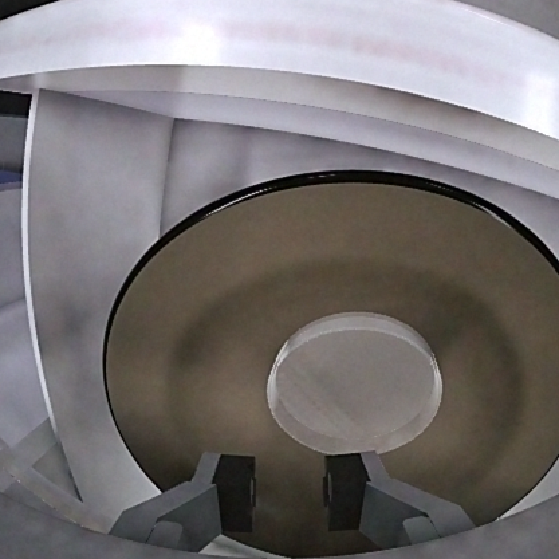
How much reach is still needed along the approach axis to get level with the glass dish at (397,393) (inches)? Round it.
About 2 inches along the axis.

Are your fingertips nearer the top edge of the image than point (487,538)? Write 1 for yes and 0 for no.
1.

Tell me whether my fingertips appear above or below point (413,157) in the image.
In the image, the fingertips are below point (413,157).

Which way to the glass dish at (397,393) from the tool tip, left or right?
Looks like right.

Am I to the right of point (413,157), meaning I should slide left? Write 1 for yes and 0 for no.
0

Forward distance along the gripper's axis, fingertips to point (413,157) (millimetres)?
Something like 80 millimetres.

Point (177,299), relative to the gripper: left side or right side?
My answer: left.

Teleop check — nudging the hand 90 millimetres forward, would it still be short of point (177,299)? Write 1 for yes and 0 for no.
0

